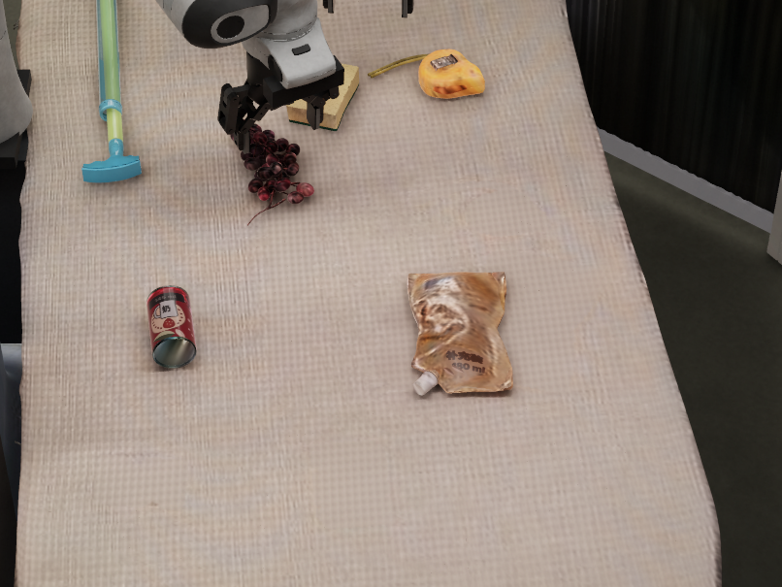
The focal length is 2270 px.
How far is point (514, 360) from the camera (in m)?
2.564
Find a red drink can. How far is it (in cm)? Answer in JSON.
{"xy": [164, 322], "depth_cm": 254.3}
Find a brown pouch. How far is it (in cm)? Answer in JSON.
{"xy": [444, 347], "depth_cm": 254.7}
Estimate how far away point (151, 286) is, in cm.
265.8
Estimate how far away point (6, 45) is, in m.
2.778
